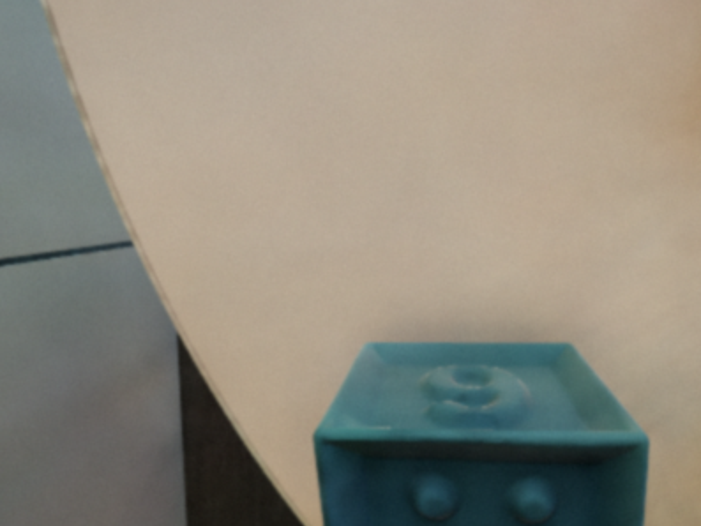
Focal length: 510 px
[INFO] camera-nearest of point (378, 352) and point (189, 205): Point (378, 352)
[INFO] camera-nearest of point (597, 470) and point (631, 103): Point (597, 470)
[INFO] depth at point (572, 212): 5.9 inches
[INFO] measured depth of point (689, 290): 5.6 inches
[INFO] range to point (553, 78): 5.7 inches
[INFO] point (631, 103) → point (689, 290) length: 2.4 inches
